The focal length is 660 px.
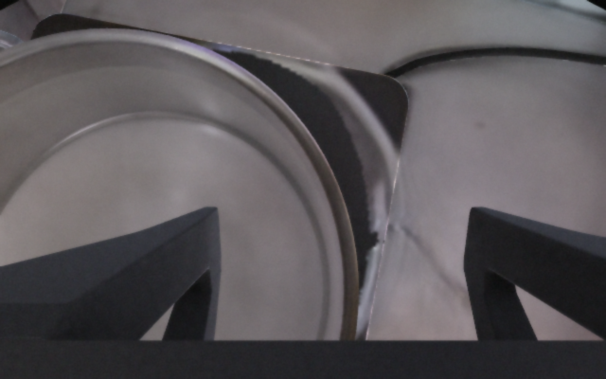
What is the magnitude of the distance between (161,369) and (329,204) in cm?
28.4

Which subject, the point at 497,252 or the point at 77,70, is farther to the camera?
the point at 77,70

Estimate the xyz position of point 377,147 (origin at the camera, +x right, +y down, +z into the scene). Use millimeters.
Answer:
(52, -30, 465)

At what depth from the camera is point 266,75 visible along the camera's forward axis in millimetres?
474

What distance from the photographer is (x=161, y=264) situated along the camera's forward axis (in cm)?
8.6

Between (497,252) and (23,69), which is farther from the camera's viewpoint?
(23,69)

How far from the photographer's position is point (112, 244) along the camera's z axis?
8.7 centimetres

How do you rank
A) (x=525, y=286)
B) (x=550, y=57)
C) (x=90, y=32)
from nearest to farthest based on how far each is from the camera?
(x=525, y=286) < (x=90, y=32) < (x=550, y=57)

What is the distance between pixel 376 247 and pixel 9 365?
1.341 feet

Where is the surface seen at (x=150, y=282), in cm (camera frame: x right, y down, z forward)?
(-1.9, 1.2, 8.1)

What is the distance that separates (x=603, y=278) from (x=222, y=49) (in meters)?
0.425

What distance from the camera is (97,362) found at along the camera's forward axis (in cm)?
5.2

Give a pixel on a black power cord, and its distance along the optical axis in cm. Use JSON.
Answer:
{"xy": [565, 55], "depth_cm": 51.4}

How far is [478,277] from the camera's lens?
0.126 metres

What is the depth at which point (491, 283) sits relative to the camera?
122 mm

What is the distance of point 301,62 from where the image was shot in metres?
0.476

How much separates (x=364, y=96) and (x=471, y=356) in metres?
0.428

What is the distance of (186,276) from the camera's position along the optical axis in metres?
0.101
